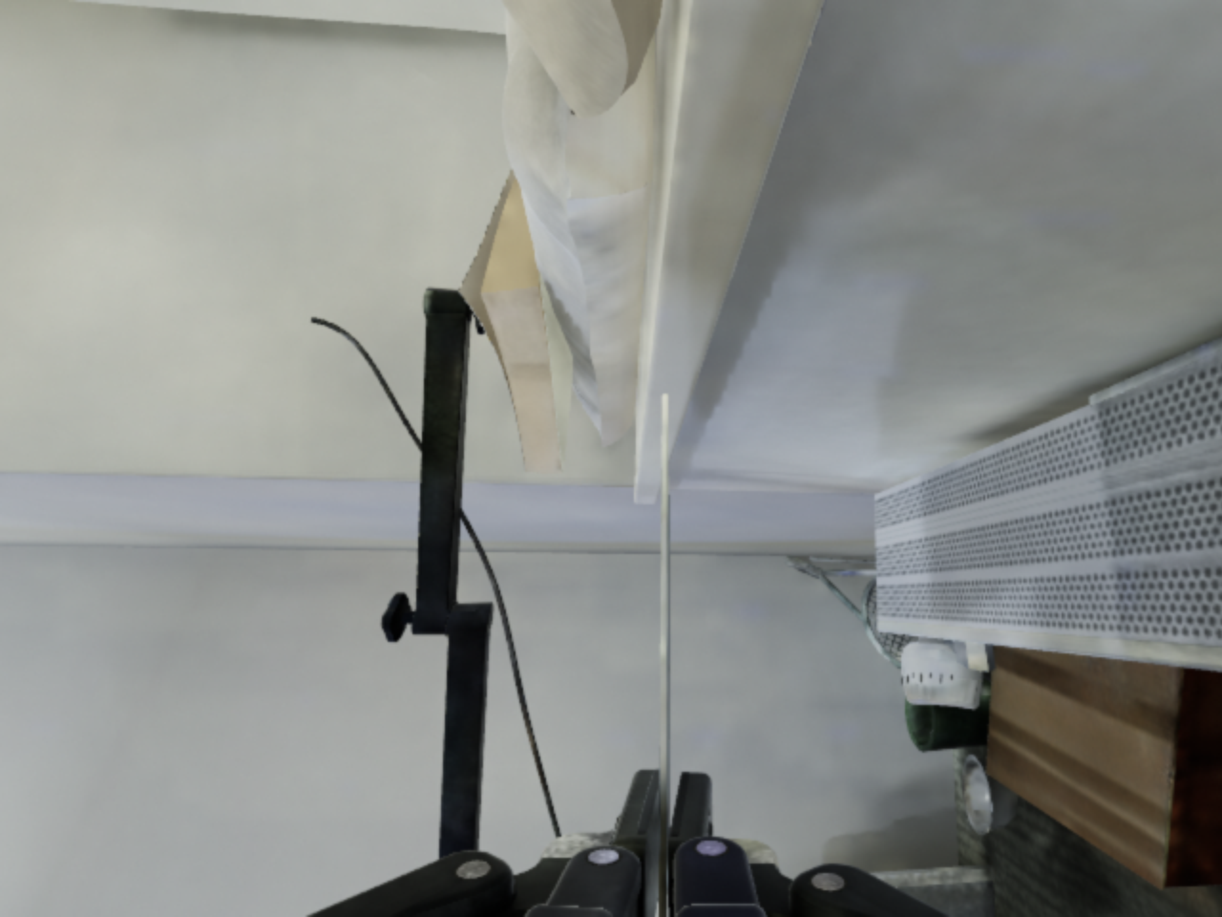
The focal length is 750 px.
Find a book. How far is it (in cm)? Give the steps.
Location: (537, 398)
Edges: (486, 230), (561, 473)
Size in pixels = √((561 − 486)² + (473 − 230)²) = 254 px
True size ≈ 15.6 cm
Distance = focal length × true size / size in pixels = 750 × 15.6 / 254 = 46.1 cm
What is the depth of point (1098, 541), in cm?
33.7
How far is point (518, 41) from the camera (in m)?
0.26
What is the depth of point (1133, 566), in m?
0.31
